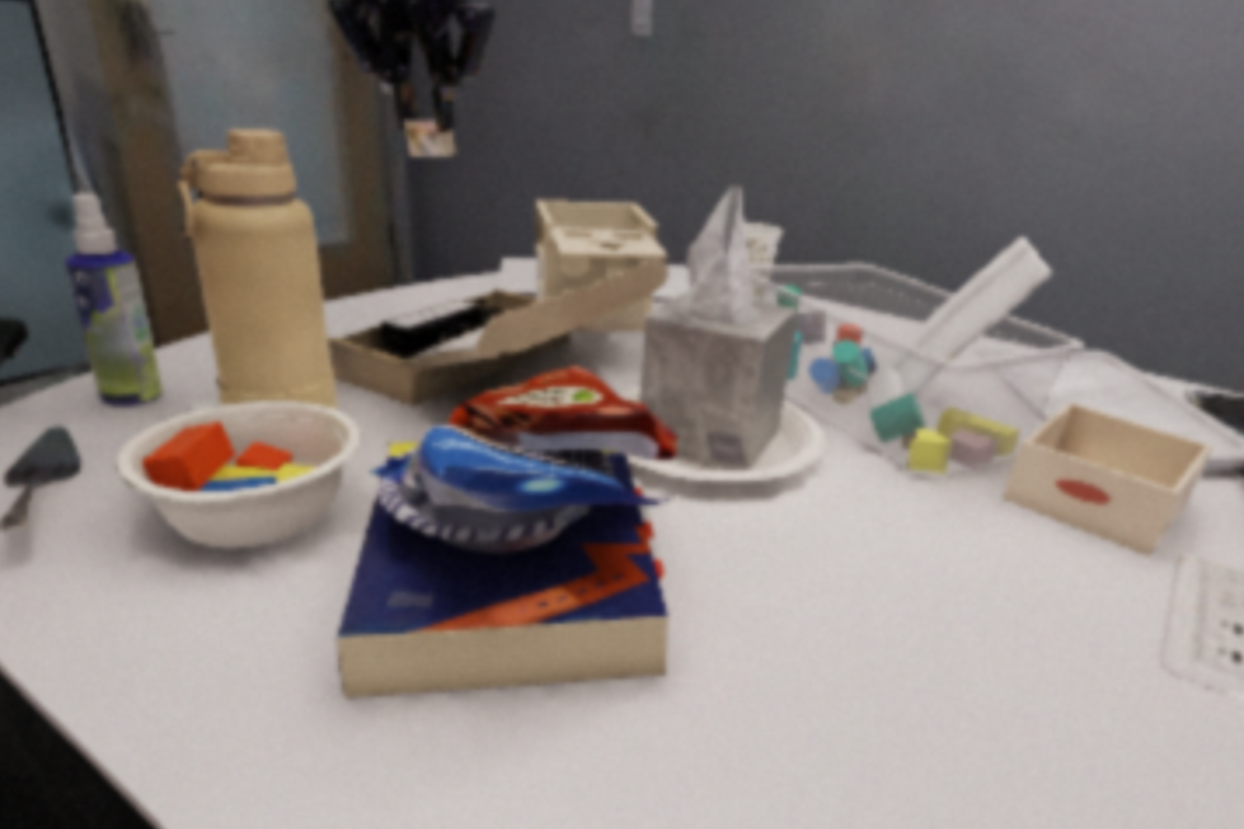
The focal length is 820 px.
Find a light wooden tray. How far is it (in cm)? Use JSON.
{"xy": [1134, 492], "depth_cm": 68.2}
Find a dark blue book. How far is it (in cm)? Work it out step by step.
Position in the image: (412, 621)
Edges: (349, 598), (662, 576)
Apparent size = sqrt((662 - 349)^2 + (598 - 576)^2) = 314 px
True size ≈ 18.6 cm
Distance from the camera = focal length * true size / apparent size = 820 * 18.6 / 314 = 48.6 cm
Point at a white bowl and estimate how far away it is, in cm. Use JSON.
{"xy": [318, 447], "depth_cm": 66.4}
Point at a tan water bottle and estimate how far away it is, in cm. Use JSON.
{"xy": [259, 287], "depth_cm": 66.4}
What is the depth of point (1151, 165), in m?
1.98
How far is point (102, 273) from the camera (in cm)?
71.3
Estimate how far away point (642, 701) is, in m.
0.49
